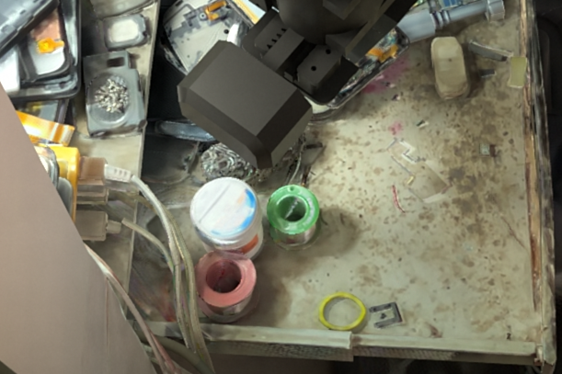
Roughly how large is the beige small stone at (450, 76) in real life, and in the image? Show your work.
Actual size ≈ 3.7 cm
Edge pixels: (445, 36), (453, 98)
Size in the image = sqrt((453 - 445)^2 + (98 - 36)^2) = 63 px
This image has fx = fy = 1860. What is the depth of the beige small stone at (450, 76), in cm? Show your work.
Distance from the camera = focal length * actual size / size in the image = 1860 * 3.7 / 63 = 109.2 cm
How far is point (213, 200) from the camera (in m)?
1.018
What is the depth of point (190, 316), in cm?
100.6
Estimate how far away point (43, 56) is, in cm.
103.2
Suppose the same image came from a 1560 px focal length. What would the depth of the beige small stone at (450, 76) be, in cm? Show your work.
Distance from the camera = focal length * actual size / size in the image = 1560 * 3.7 / 63 = 91.6 cm
